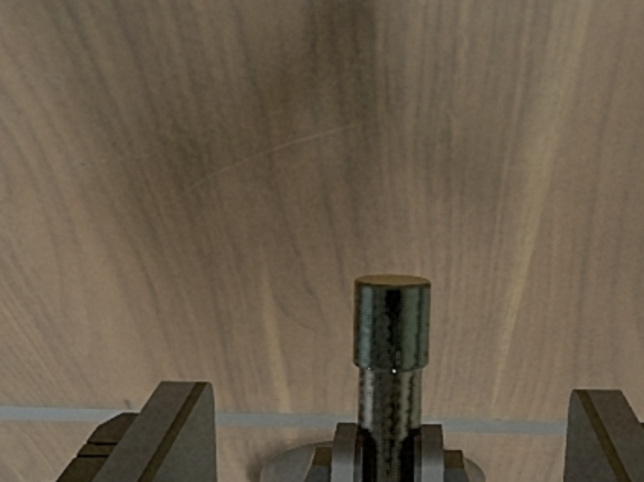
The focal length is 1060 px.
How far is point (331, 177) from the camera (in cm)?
37.3
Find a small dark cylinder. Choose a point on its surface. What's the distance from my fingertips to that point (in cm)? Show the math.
Where the fingertips would meet: pixel (391, 455), depth ≈ 15.4 cm
Small dark cylinder: pixel (387, 326), depth ≈ 23.6 cm
Ahead = object depth − fingertip depth = 23.6 − 15.4 = 8.2 cm
Right of the fingertips ≈ -0.3 cm
Down from the fingertips ≈ -1.9 cm
Total distance = √(ahead² + right² + down²) = √(8.2² + (-0.3)² + (-1.9)²) = 8.4 cm
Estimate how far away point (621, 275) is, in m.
0.433
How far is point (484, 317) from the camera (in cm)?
46.6
